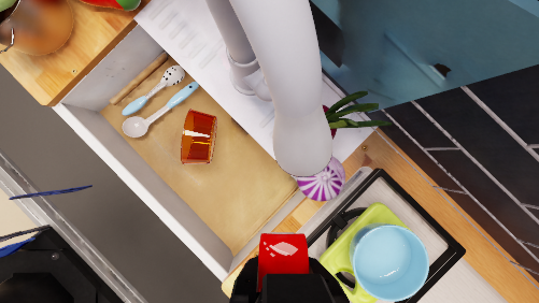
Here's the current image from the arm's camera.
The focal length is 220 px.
jaw tip to the orange container at (197,125) distance ... 21 cm.
jaw tip to the dark red onion at (332,120) distance ... 14 cm.
jaw tip to the blue bowl at (394,274) distance ... 16 cm.
